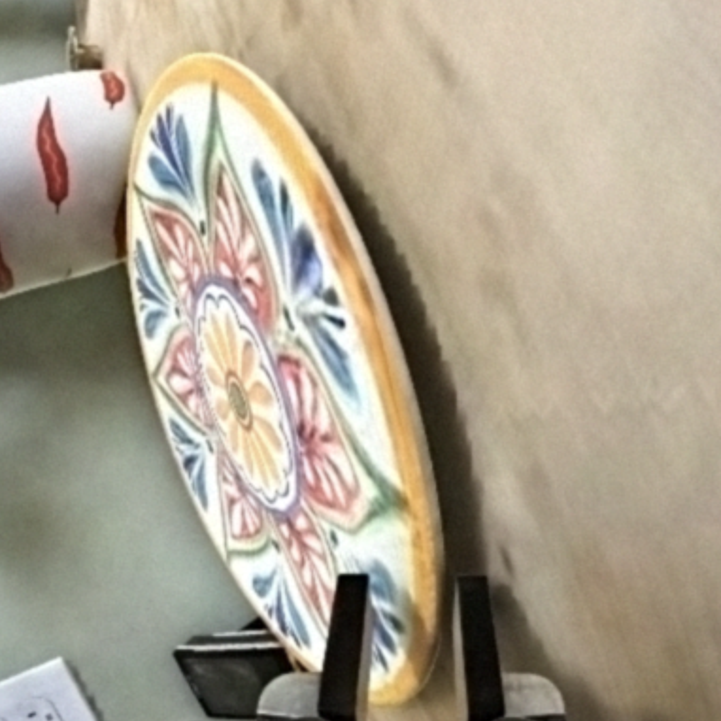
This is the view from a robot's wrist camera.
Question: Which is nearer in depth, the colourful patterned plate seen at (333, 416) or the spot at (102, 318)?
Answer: the colourful patterned plate seen at (333, 416)

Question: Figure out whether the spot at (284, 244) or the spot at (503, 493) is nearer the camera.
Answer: the spot at (503, 493)

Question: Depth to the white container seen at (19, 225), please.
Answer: 0.246 m

